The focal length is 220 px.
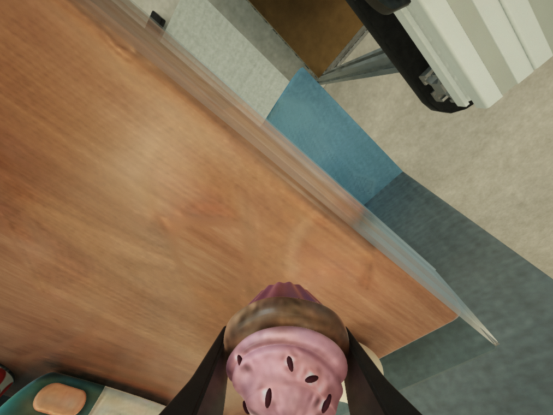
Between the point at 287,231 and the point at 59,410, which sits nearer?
the point at 287,231

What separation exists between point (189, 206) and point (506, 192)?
45.89 inches

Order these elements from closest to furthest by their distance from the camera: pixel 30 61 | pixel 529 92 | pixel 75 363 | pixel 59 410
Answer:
1. pixel 30 61
2. pixel 59 410
3. pixel 75 363
4. pixel 529 92

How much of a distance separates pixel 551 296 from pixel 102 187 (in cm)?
30.9

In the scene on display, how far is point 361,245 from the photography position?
13.7 centimetres

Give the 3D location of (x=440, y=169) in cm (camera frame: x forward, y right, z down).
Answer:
(79.4, 59.4, -13.9)

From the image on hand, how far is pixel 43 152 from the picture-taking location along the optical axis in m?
0.111

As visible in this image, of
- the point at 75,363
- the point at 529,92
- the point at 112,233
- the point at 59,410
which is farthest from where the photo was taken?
the point at 529,92

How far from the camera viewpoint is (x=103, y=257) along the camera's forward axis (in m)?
0.144

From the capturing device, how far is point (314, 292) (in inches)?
6.20

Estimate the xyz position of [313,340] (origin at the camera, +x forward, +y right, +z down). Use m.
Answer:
(0.074, 0.012, 0.045)

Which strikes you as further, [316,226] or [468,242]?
[468,242]

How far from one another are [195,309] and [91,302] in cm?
7.8

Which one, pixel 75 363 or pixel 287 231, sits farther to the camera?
pixel 75 363

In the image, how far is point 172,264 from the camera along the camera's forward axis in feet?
0.480

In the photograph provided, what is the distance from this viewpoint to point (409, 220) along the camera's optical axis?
271mm

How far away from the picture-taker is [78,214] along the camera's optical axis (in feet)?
0.423

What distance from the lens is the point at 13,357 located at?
0.201 meters

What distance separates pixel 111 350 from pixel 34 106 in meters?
0.201

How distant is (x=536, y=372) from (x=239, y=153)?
24.6cm

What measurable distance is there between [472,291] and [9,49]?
1.101ft

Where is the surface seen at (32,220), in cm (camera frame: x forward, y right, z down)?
(13.1, -14.7, 0.8)

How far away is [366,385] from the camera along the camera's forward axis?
0.073m
